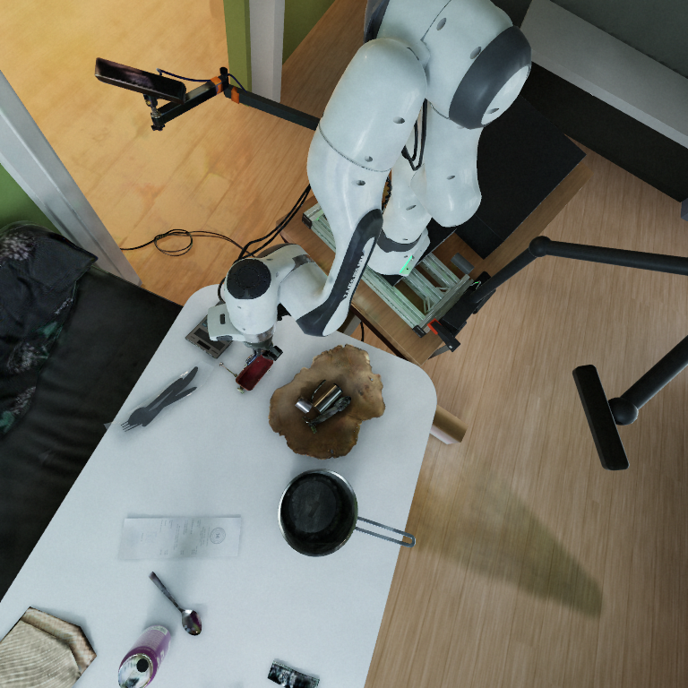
- What's the camera depth reading for the white paper seen at (176, 543)?
A. 16 in
B. 32 in
C. 132 in
D. 65 in
- B
- How far is the silver pot seen at (320, 494) from me, looking through this camera?
A. 35 in
B. 21 in
- A
- Would you say the brown irregular tray seen at (285, 414) or the purple soda can seen at (146, 663) is farther from the camera?
A. the purple soda can
B. the brown irregular tray
- B
- How far are the white paper seen at (176, 543) and the black silver strip seen at (288, 678) from each other?
A. 4 in
B. 2 in
C. 15 in
D. 7 in
- C
- What's the as-the-crow-flies distance from the purple soda can seen at (146, 663) to the spot at (375, 141)?
A. 26 in
B. 36 in
- B
- Of the black silver strip seen at (288, 678) and the spot at (68, 418), which is a longer way from the camera?
A. the spot at (68, 418)
B. the black silver strip seen at (288, 678)
- A
